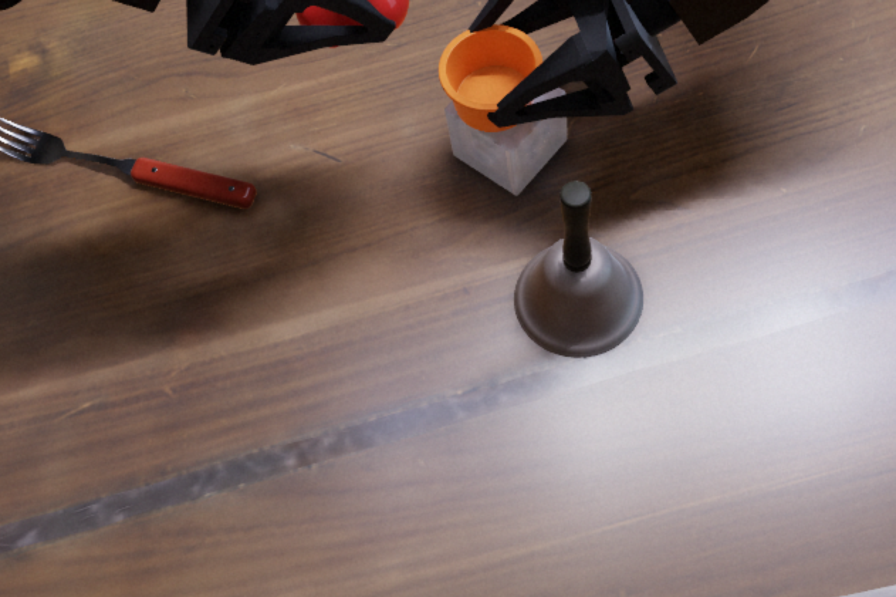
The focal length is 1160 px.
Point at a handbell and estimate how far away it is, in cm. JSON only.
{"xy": [580, 286], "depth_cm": 65.3}
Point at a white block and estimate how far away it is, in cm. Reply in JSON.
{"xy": [518, 165], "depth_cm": 71.8}
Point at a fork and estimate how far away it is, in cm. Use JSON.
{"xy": [222, 192], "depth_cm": 75.0}
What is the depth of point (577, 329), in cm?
67.5
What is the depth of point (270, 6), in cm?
56.3
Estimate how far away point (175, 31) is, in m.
0.826
